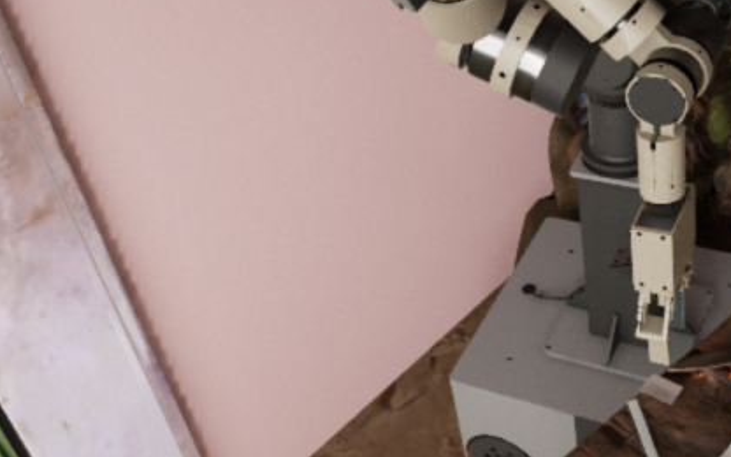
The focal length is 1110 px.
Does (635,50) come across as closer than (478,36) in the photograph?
Yes

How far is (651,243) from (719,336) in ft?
0.945

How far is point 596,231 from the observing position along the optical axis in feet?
6.291

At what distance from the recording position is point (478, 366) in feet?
6.899

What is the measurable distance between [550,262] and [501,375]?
0.318 m

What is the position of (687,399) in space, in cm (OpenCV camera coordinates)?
(35.7, 19.0, 122.4)

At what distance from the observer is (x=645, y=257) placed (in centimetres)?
107.2

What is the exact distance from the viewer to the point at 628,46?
99.3cm

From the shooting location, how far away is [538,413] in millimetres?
2021

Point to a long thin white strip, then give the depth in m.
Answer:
(645,442), 1.189 m

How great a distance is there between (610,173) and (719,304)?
47.0 cm

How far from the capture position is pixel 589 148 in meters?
1.844

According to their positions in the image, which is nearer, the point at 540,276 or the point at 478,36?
the point at 478,36

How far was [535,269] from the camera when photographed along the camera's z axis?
2.275 meters

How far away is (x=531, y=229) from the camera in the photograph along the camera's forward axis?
2.664 metres

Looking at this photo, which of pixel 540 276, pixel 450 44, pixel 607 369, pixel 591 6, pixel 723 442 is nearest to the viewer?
pixel 591 6

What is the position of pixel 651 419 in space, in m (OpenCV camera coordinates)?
(0.313, 0.209, 1.213)
